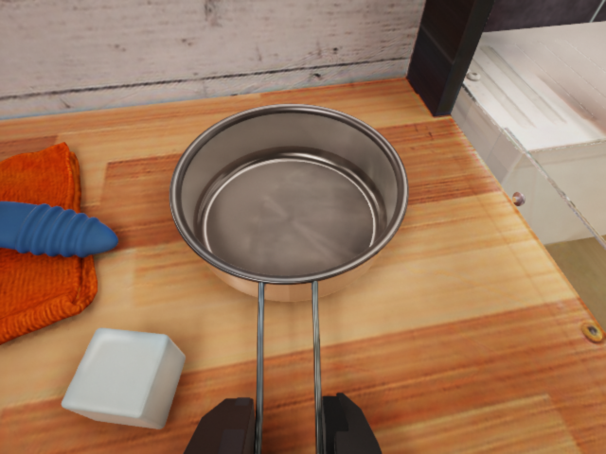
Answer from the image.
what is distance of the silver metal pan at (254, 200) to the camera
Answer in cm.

About 18.0 cm.

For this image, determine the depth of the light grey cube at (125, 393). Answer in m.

About 0.106 m.

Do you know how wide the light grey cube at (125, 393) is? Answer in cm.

About 3.2 cm.

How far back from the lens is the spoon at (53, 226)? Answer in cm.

About 14.9 cm.

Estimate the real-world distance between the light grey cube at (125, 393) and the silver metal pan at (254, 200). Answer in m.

About 0.101 m.

